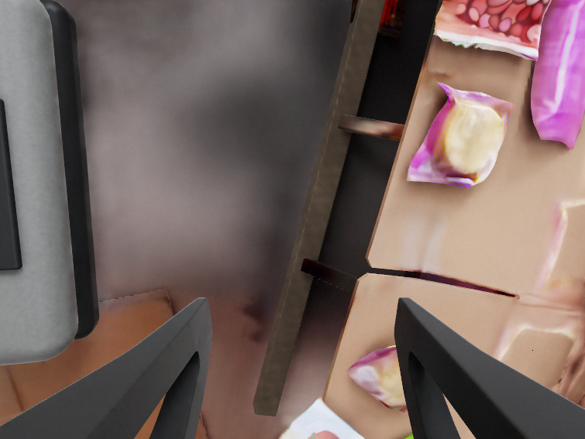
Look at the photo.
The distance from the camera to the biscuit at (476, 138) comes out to 223 millimetres.
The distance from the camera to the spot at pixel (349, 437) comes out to 251 millimetres.
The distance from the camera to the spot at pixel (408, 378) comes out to 99 millimetres.
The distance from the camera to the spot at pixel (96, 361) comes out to 707 millimetres.
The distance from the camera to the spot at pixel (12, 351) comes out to 486 millimetres.
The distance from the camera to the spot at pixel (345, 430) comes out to 251 millimetres.
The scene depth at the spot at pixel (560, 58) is 228 millimetres.
